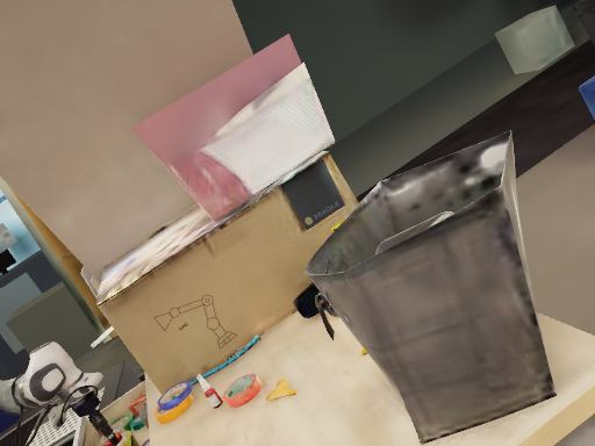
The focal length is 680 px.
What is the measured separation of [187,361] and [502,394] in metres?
1.041

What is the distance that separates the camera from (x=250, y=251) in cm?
186.7

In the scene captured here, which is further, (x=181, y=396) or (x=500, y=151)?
(x=181, y=396)

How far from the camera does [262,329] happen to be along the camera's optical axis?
189.8cm

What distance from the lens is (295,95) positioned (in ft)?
6.264

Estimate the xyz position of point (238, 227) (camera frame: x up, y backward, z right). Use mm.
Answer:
(-11, -1851, -160)

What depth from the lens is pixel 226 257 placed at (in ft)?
6.079

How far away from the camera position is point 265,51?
6.162 feet

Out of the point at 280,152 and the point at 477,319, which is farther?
the point at 280,152

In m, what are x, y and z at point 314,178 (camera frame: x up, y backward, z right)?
(0.124, -1.886, 0.047)

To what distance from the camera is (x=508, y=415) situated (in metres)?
1.023

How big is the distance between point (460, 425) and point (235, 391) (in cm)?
72.1

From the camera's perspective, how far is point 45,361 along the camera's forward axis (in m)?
1.851

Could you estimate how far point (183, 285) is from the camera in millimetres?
1833

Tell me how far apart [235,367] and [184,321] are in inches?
7.46

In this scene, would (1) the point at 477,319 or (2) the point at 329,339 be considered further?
(2) the point at 329,339

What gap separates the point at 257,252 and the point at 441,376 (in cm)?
90.8
